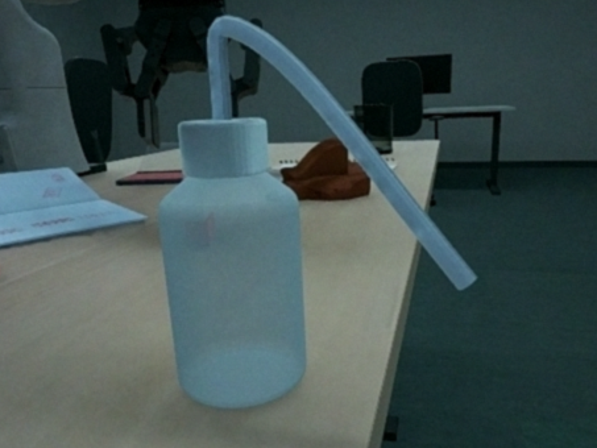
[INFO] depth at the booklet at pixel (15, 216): 535 millimetres.
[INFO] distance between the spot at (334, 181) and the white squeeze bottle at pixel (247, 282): 409 millimetres.
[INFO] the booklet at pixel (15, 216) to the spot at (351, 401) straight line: 483 millimetres.
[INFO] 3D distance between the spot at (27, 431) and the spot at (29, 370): 49 millimetres.
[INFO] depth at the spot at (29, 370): 223 millimetres.
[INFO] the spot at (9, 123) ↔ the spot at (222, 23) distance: 744 millimetres.
